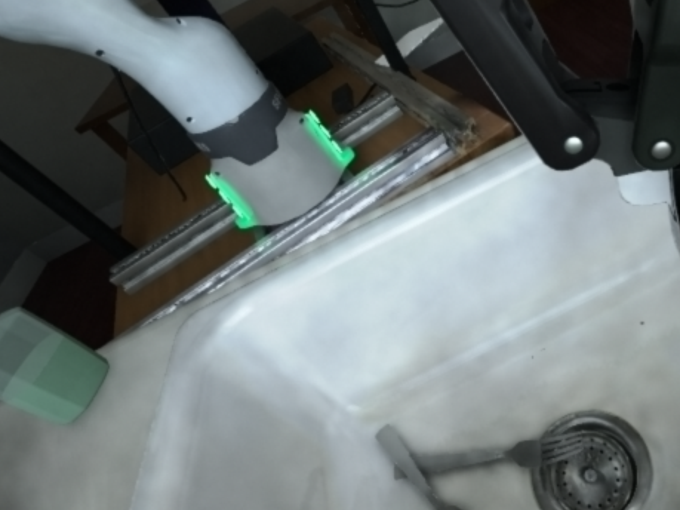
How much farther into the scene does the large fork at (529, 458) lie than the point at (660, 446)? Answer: 7.1 centimeters
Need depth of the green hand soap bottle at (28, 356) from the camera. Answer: 56.9 centimeters
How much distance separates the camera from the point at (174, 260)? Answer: 90.5 centimeters
